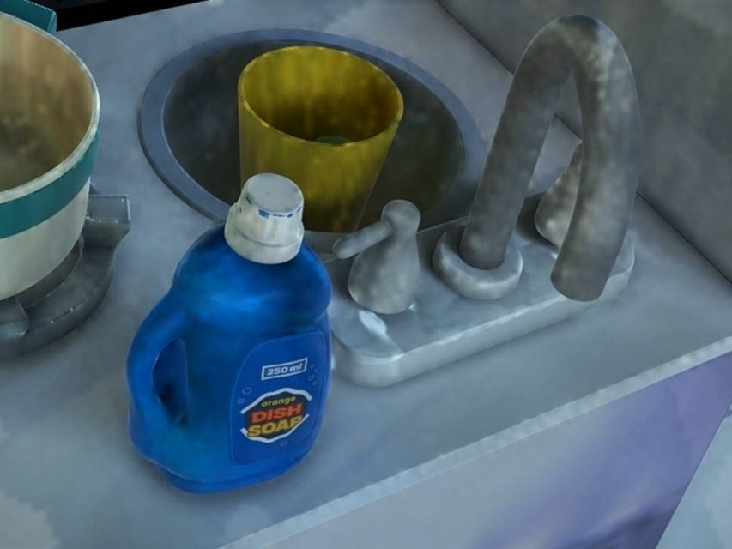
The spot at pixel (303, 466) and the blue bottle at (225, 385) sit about 7 centimetres from each other.
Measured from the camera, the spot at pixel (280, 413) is 52 centimetres away.
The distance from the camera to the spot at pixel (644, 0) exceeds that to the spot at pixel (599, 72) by 18 centimetres.
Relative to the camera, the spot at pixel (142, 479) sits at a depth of 54 centimetres.
